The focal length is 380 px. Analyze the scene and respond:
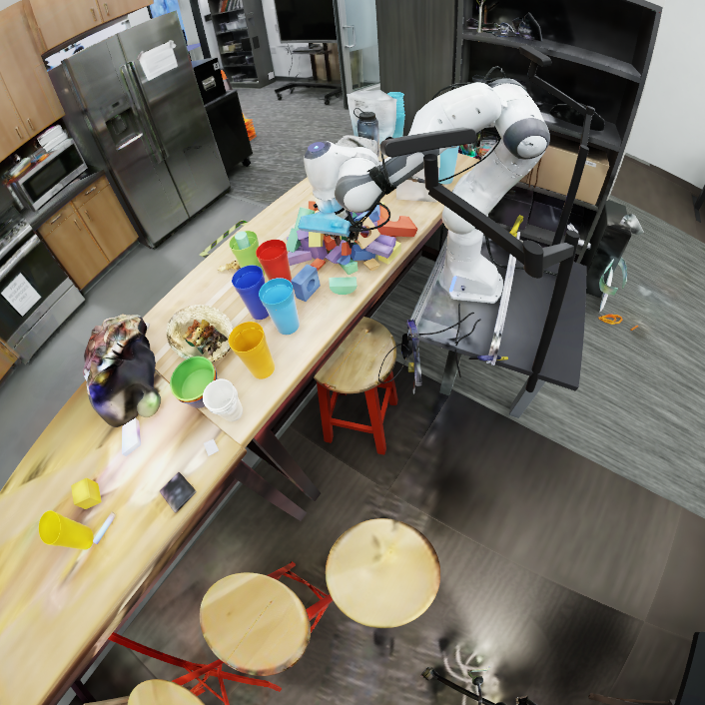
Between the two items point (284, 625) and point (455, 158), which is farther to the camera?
point (455, 158)

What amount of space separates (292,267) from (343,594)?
100.4cm

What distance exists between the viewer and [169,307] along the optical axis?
1157 mm

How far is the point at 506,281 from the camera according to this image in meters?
1.199

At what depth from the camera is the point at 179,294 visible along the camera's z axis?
1185 millimetres

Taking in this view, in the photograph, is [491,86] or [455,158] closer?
[491,86]

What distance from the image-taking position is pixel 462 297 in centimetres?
121.5

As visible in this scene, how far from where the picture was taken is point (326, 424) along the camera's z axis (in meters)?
1.692

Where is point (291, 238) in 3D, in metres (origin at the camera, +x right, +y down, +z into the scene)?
(-0.197, -0.363, 1.171)

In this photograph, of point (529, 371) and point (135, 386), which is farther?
point (529, 371)

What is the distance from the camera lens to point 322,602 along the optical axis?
1.166 m

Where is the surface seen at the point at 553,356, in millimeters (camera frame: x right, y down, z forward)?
(631, 16, 1087)

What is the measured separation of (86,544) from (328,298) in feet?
3.175

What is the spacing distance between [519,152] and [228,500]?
1824 mm

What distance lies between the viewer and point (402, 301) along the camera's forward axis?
7.560 feet

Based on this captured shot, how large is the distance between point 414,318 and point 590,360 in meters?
1.434

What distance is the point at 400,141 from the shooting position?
1.856 feet
